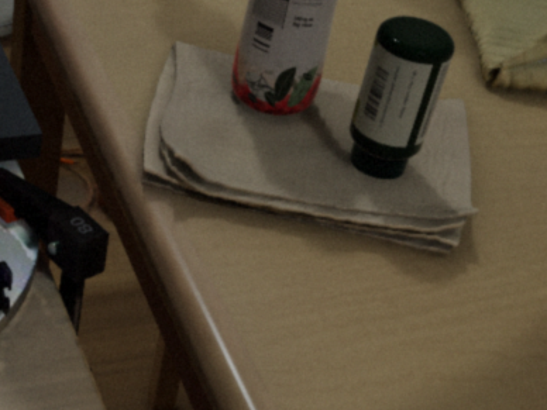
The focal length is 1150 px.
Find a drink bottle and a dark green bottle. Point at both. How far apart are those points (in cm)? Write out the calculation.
Drink bottle: at (289, 65), depth ≈ 79.1 cm
Dark green bottle: at (391, 134), depth ≈ 74.6 cm
Offset across the image ≈ 7.6 cm
Depth offset = 79.1 - 74.6 = 4.5 cm
Total distance = sqrt(offset across the image^2 + depth offset^2) = sqrt(7.6^2 + 4.5^2) = 8.8 cm
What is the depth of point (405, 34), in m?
0.73
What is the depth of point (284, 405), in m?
0.62
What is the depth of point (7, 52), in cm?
229.4
